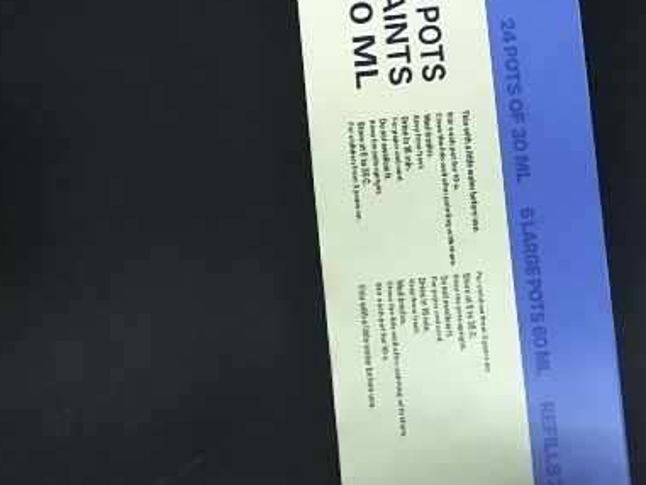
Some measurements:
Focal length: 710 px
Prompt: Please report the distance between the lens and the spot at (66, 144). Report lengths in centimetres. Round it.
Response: 25 cm from the camera.

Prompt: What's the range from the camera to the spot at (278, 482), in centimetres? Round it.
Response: Somewhere near 22 cm.

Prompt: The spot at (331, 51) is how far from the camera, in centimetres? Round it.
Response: Looks like 19 cm.

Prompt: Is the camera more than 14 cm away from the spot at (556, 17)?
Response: yes

